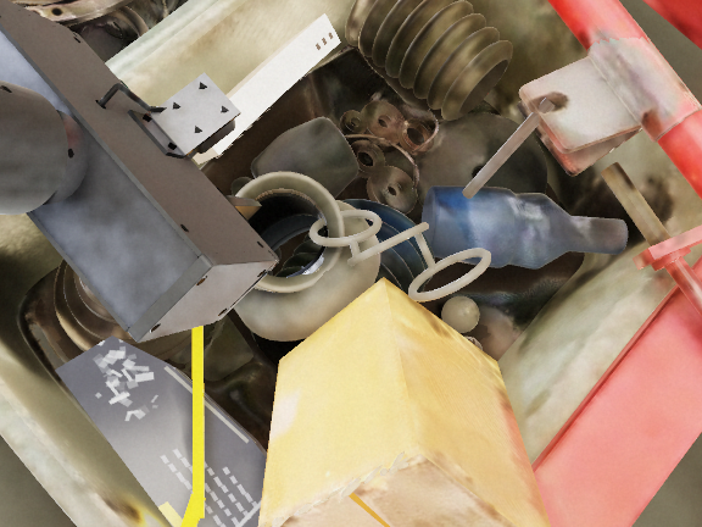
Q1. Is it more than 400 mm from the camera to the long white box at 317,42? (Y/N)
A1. Y

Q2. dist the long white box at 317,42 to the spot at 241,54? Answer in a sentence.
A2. The distance is about 62 mm.

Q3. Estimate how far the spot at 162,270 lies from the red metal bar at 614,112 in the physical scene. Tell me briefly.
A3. About 383 mm.

